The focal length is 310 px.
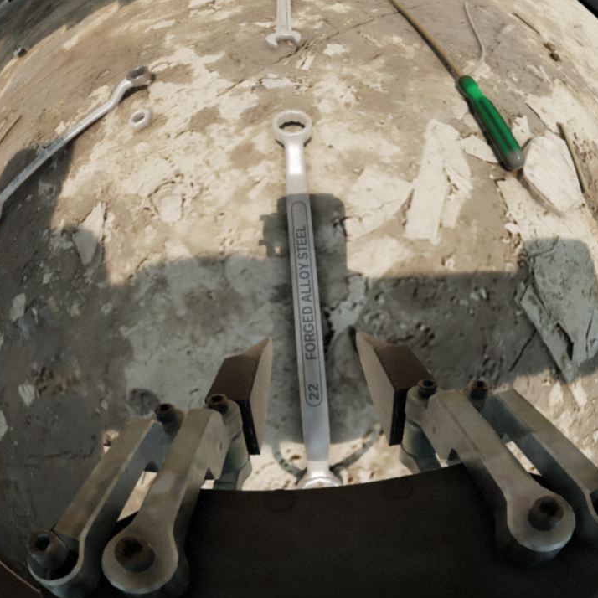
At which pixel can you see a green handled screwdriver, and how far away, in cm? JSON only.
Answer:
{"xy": [507, 140], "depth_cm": 19.1}

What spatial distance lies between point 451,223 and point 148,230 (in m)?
0.23

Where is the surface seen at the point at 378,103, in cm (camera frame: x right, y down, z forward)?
(6.9, -17.0, 22.2)

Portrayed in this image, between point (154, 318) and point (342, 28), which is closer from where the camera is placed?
point (154, 318)

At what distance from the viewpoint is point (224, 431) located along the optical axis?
0.06m

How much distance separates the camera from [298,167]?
0.660ft

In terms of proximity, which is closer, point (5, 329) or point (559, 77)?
point (5, 329)

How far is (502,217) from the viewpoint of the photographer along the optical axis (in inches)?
7.95

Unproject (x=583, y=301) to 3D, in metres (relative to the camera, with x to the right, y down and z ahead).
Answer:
(0.254, 0.003, 0.188)

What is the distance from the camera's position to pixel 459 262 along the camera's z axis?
0.646 ft

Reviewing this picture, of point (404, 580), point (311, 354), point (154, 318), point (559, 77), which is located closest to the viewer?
point (404, 580)

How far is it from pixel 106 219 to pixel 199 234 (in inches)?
3.57

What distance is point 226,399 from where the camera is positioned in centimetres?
6.9

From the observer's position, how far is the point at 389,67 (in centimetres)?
23.0

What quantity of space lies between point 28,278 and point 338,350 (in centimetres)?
28.3

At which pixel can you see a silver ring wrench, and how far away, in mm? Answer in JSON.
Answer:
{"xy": [311, 402], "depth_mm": 168}

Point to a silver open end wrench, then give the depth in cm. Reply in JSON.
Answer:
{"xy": [285, 12], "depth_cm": 24.3}

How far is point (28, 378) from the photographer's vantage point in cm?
19.1

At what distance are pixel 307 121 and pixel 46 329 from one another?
0.896ft

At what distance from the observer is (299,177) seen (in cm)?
20.2
